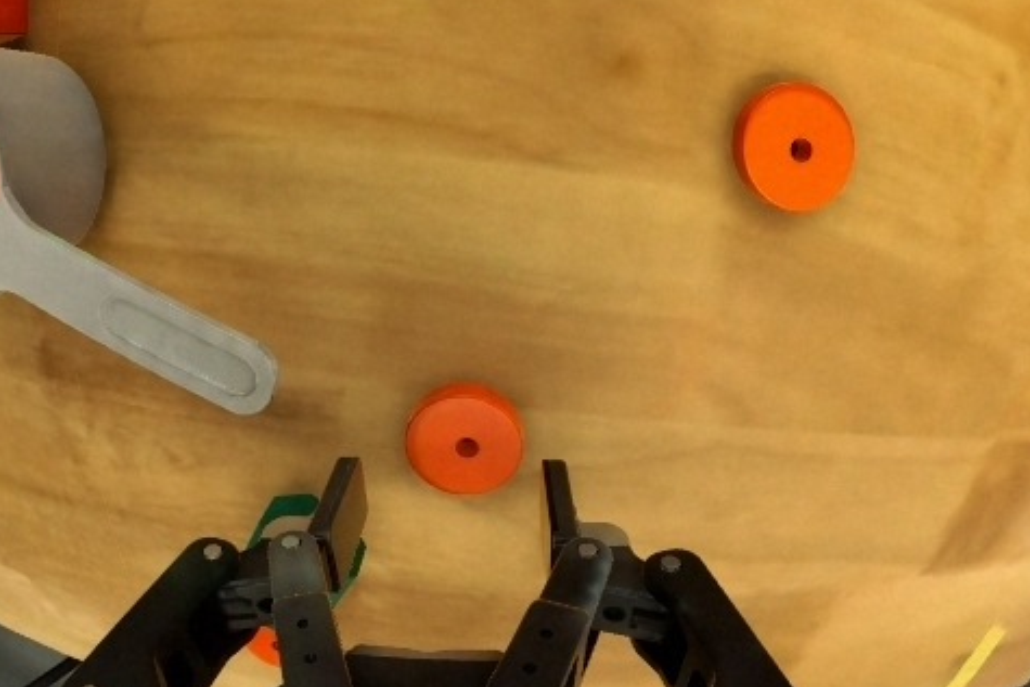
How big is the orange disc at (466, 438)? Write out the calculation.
Real size ~ 3.6 cm
Endpoints: (406, 438), (522, 438)
Apparent size = 522 - 406 = 116 px
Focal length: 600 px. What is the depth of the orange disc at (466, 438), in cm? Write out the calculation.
Distance from the camera = focal length * real size / apparent size = 600 * 3.6 / 116 = 18.6 cm
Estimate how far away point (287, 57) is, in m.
0.15
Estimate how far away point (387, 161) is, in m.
0.17
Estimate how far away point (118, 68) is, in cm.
15.4
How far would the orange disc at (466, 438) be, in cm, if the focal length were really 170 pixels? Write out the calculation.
Distance from the camera = focal length * real size / apparent size = 170 * 3.6 / 116 = 5.3 cm
